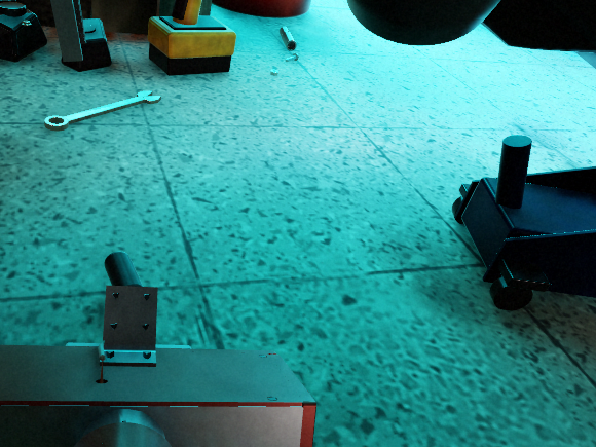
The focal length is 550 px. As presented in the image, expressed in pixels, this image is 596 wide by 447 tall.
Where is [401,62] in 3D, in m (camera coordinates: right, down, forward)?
(0.192, -0.307, 1.111)

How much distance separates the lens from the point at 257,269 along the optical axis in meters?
0.508

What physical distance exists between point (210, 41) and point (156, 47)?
0.271 feet

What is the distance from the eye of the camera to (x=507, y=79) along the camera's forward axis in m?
1.146

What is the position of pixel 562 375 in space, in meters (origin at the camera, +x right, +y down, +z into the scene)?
(0.219, 0.129, 0.485)

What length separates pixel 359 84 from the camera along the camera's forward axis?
965mm

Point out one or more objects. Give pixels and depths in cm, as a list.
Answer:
- black angular block (9, 19): 76.5 cm
- yellow impact wrench (172, 41): 79.9 cm
- blue lift stand (521, 225): 53.2 cm

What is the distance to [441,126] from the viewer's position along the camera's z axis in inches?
34.77

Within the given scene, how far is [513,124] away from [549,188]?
37.2cm

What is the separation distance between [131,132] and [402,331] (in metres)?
0.407

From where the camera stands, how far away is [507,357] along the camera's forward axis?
488 millimetres

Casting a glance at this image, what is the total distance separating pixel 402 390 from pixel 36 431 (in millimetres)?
295

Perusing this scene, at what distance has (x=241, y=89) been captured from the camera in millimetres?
848

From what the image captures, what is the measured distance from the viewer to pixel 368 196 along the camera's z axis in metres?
0.663

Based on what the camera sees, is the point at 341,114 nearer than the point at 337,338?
No

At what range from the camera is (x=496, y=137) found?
35.15 inches

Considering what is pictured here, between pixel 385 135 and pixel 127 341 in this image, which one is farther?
pixel 385 135

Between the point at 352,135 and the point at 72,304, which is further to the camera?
the point at 352,135
